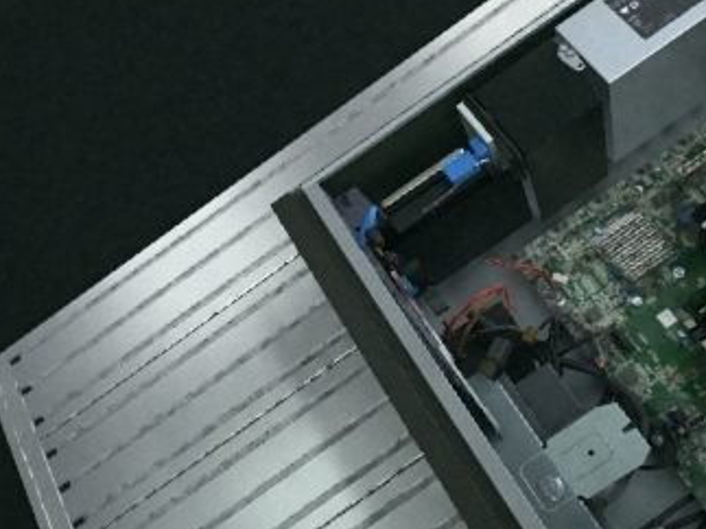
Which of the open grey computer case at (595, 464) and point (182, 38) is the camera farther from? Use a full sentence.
Out of the open grey computer case at (595, 464) and point (182, 38), the one further from the camera is point (182, 38).

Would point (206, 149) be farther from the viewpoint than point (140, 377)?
Yes.

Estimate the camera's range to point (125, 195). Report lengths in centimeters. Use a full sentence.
Seen from the camera, point (125, 195) lies at a depth of 195.3 centimeters.

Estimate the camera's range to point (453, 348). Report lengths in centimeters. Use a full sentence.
Along the camera's viewing axis, point (453, 348) is 71.3 centimeters out.

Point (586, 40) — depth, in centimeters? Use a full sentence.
Looking through the camera, point (586, 40) is about 65.0 centimeters away.

